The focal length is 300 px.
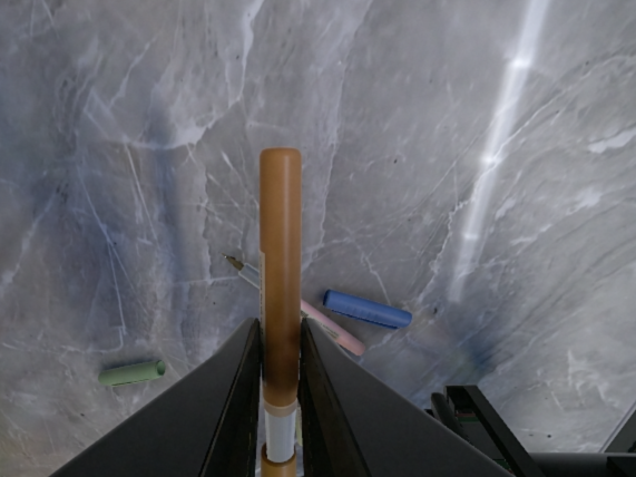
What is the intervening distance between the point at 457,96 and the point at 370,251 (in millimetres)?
95

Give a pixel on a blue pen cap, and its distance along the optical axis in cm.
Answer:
[382,319], 20.7 cm

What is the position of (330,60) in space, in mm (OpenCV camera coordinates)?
(4, -91, 168)

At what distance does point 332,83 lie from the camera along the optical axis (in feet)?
0.561

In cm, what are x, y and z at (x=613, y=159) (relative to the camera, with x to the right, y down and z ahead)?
(15.5, -4.0, 19.1)

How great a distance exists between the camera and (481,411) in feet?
0.432

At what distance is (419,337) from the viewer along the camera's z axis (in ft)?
0.754

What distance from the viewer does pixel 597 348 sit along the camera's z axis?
235 mm

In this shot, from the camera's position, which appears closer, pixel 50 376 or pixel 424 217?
pixel 424 217

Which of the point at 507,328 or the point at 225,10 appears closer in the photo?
the point at 225,10

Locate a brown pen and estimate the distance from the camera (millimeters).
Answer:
[274, 311], 77 millimeters

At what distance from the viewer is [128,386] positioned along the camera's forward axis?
245mm

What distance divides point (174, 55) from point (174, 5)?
22 millimetres

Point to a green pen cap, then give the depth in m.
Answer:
(142, 371), 0.223 m

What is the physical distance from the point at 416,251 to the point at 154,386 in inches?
9.88

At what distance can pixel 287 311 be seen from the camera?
7.8cm

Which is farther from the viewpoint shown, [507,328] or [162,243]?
[507,328]

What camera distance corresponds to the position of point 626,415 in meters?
0.258

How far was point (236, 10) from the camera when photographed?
0.158 meters

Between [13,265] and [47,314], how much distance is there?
4.7 centimetres
